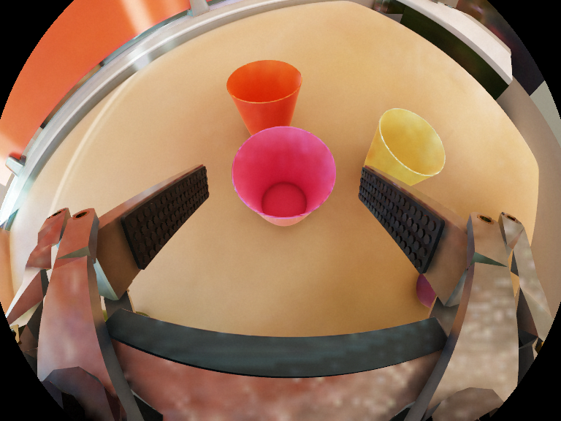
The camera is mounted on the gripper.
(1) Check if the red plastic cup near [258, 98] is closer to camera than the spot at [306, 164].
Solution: no
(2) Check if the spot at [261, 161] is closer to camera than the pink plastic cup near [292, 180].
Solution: yes
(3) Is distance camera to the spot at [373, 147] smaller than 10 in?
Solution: yes
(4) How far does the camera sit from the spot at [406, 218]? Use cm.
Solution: 6.5 cm, roughly.
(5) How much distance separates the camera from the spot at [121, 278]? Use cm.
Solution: It's 4.7 cm away.
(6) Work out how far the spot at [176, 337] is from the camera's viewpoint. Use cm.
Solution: Maybe 1.8 cm.
